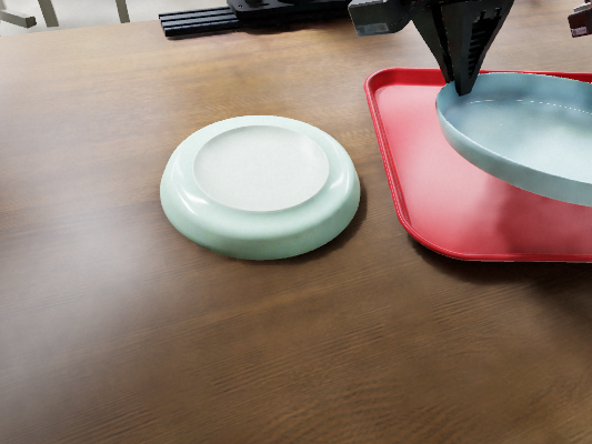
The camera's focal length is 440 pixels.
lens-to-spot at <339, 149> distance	41.5 cm
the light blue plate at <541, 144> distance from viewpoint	32.7 cm
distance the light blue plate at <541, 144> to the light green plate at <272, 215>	20.7 cm
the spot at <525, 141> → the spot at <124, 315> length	31.8 cm
